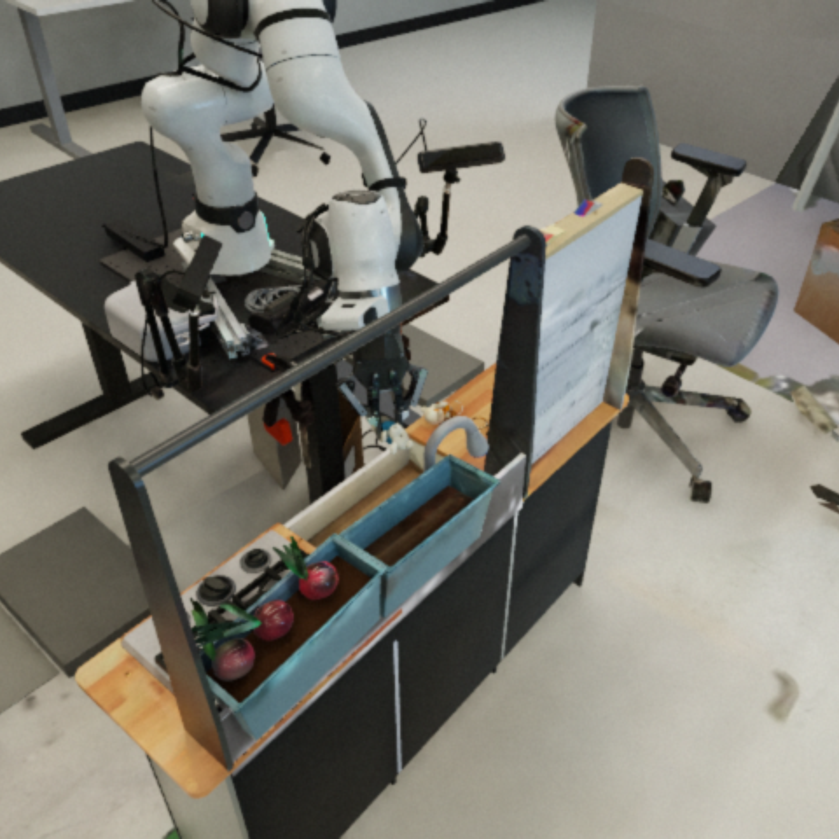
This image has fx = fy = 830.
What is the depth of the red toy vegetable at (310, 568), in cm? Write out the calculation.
Physical span ≈ 9.3 cm
Opposite edges: (290, 537), (328, 595)
Apparent span = √((328 - 290)² + (595 - 537)²) = 69 px
Distance from the camera = focal length × physical span / apparent span = 830 × 9.3 / 69 = 111.9 cm
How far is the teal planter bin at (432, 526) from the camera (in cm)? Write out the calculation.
Physical span ≈ 22.8 cm
Opposite edges: (379, 562), (496, 478)
Apparent span = √((496 - 379)² + (562 - 478)²) = 144 px
Distance from the camera = focal length × physical span / apparent span = 830 × 22.8 / 144 = 131.4 cm
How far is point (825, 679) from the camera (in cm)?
190.3
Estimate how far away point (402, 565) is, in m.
1.17
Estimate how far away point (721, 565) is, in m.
2.16
